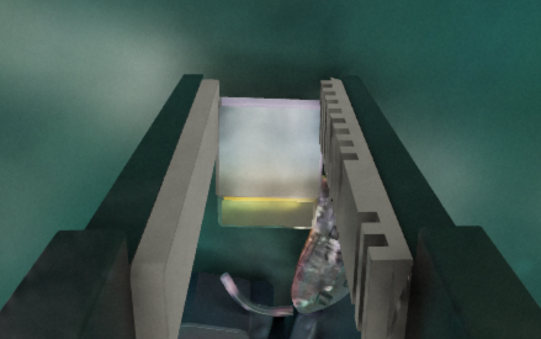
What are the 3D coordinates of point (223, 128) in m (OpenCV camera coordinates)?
(-0.008, -0.008, 0.099)

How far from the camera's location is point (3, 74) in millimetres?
107

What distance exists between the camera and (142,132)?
0.113 metres

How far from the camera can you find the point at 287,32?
4.08 inches

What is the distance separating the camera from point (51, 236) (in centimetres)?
12.5

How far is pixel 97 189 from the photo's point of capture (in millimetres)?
120

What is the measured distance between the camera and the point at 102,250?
4.5 centimetres

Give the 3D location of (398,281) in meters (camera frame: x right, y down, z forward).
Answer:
(0.012, 0.010, 0.050)

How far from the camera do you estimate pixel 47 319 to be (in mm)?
38

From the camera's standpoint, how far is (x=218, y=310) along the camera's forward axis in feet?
0.394

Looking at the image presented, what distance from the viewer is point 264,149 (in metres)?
0.101
